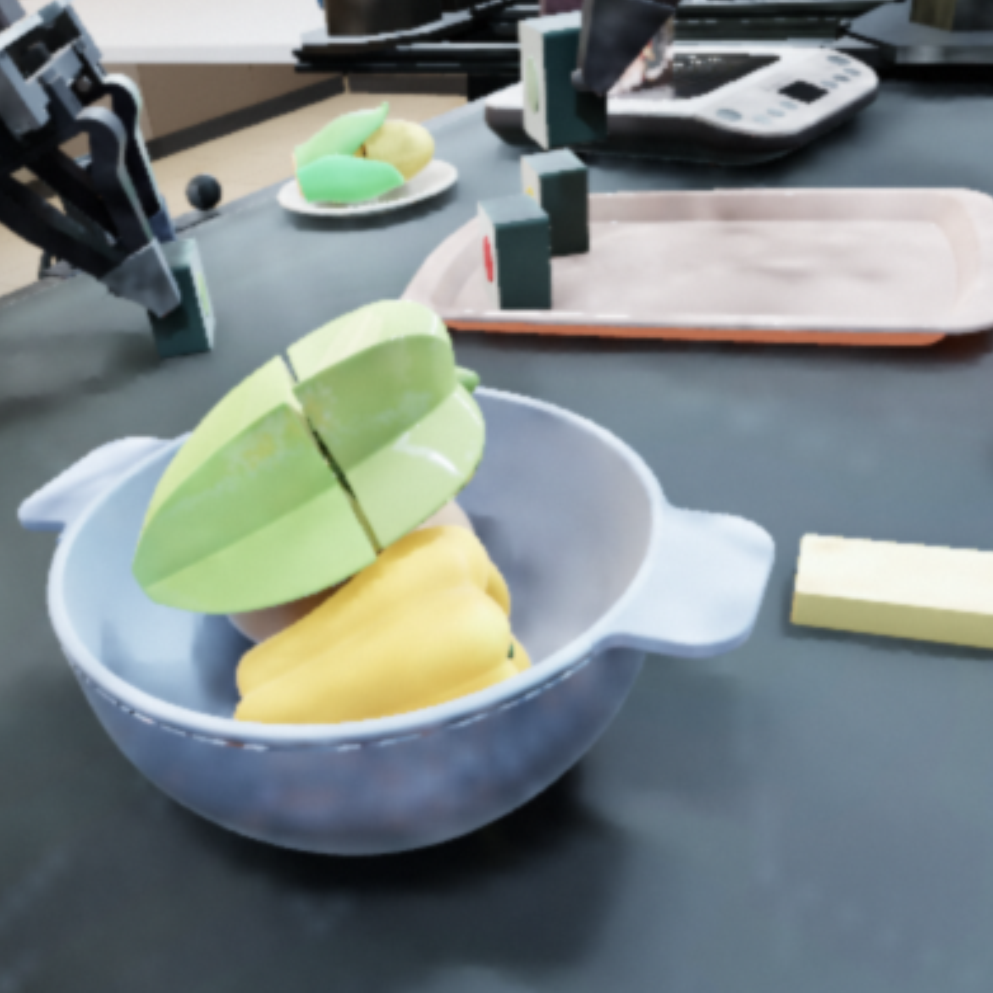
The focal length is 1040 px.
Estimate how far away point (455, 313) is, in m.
0.396
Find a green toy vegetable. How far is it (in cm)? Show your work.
Pixel: (318, 443)
Edges: (142, 590), (456, 365)
Span in pixels = √((456 - 142)² + (590 - 365)²) = 386 px
Physical span ≈ 7.4 cm
Depth = focal length × physical span / span in pixels = 1040 × 7.4 / 386 = 19.9 cm
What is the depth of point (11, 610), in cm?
29.1
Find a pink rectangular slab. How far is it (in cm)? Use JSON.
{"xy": [816, 247], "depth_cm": 43.1}
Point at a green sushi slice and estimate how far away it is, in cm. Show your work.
Pixel: (544, 120)
Edges: (549, 15), (571, 147)
Span in pixels = √((571 - 549)² + (147 - 15)²) = 134 px
Physical span ≈ 4.5 cm
Depth = focal length × physical span / span in pixels = 1040 × 4.5 / 134 = 34.9 cm
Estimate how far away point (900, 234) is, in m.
0.430
